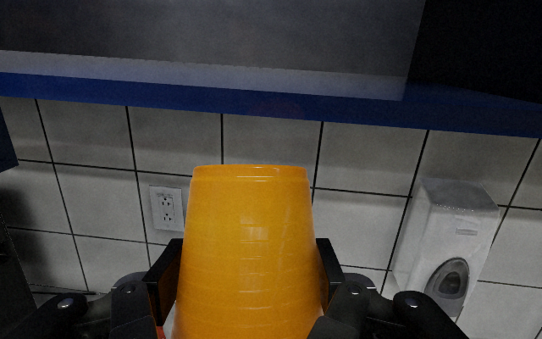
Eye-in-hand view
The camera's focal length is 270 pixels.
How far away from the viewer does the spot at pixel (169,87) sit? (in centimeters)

19.6 cm

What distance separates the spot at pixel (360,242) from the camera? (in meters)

0.638 m

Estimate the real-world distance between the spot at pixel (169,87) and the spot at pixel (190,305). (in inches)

5.8 in

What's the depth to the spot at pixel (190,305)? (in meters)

0.111 m

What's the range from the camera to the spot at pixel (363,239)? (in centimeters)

63.4 cm

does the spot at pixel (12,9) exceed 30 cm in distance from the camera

yes

